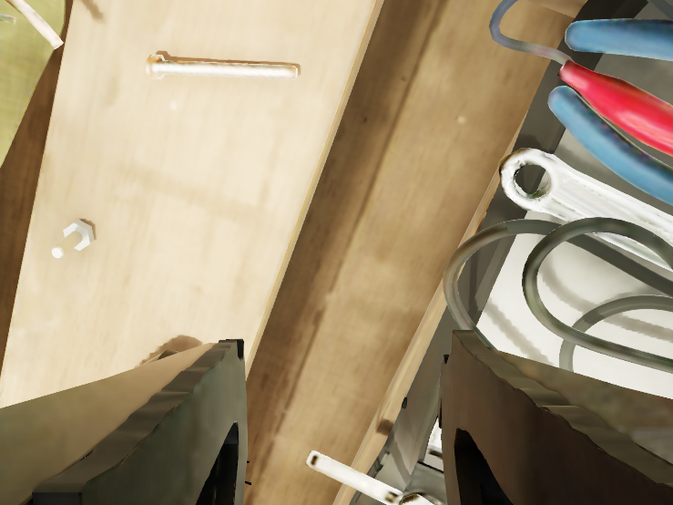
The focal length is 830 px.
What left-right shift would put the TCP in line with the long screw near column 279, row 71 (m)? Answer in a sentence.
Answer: Measured left/right from the fingertips, the long screw near column 279, row 71 sits 0.017 m left.
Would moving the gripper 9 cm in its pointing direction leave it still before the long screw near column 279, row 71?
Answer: Yes
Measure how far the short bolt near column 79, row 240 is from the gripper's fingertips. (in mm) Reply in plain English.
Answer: Straight-line range from the fingertips to the short bolt near column 79, row 240: 214 mm.
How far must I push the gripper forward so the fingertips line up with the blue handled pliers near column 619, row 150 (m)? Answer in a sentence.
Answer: The approach-axis offset between the TCP and the blue handled pliers near column 619, row 150 is 0.130 m.
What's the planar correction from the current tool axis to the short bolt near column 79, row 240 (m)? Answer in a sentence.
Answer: To center the short bolt near column 79, row 240 on the tool axis, the gripper moves 0.091 m left and 0.055 m down.
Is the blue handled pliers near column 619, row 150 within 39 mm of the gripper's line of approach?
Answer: No
